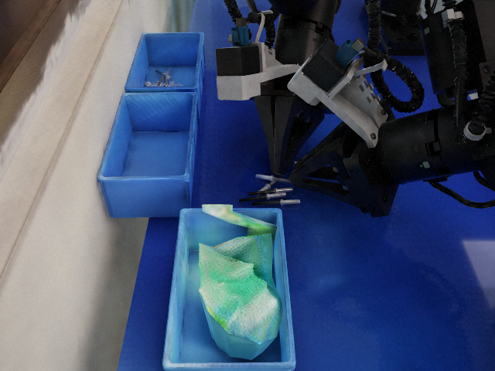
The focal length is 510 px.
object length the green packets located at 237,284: 9 centimetres
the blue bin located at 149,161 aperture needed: 9 centimetres
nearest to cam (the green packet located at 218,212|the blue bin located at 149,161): The green packet
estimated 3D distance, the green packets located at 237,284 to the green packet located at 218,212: 7 centimetres
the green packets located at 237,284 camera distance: 36 centimetres
